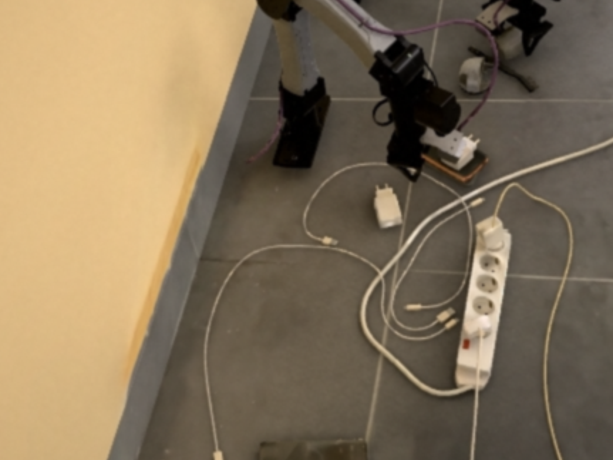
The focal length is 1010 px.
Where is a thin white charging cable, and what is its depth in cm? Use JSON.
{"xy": [216, 457], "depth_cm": 167.1}
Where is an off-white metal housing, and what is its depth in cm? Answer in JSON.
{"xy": [474, 76], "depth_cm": 205.9}
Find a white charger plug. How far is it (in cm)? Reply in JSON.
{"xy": [390, 208], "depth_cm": 191.0}
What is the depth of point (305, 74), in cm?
189.5
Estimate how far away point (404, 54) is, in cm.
167.5
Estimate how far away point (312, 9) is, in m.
1.698
